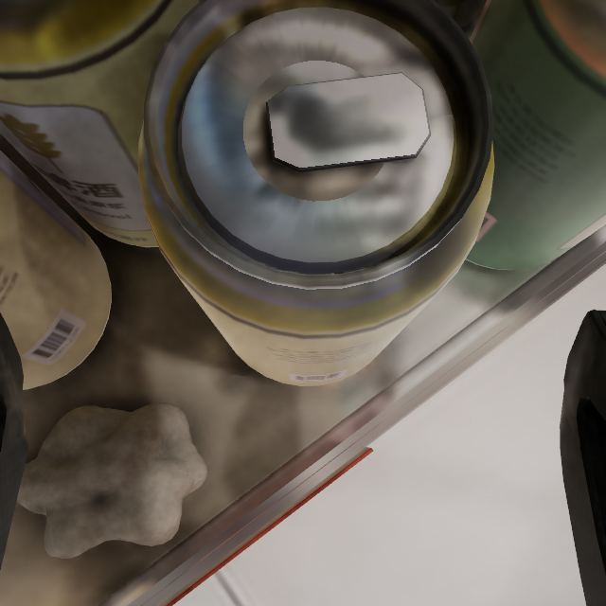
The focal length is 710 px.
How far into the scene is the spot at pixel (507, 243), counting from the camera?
about 8.9 inches

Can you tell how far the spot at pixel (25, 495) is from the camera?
about 9.0 inches

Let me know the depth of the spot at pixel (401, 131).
about 4.6 inches

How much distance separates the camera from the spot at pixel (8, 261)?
about 6.5 inches

